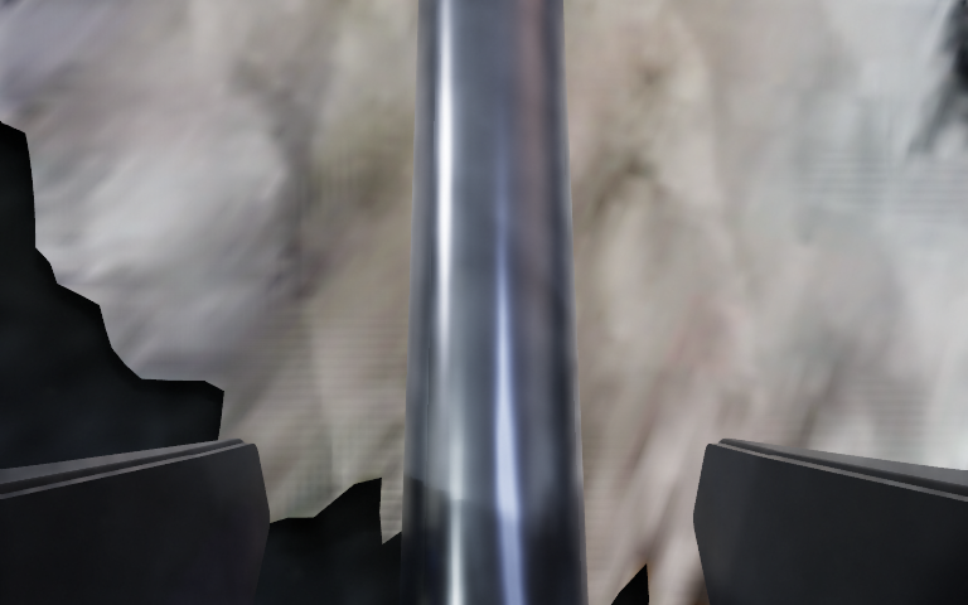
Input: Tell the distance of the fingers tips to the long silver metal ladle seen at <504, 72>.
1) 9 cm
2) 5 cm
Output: 2)
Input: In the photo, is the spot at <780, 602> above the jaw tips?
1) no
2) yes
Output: 1)
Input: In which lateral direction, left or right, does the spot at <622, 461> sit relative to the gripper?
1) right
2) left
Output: 1)
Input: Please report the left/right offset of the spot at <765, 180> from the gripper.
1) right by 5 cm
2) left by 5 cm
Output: 1)
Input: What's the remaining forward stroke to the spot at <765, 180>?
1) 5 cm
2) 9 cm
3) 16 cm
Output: 2)
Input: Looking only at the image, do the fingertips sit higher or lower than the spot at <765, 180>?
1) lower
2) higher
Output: 1)
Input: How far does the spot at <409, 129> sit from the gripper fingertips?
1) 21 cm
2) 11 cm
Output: 2)
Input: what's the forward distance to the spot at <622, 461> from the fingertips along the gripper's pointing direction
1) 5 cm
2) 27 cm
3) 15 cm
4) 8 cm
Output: 1)
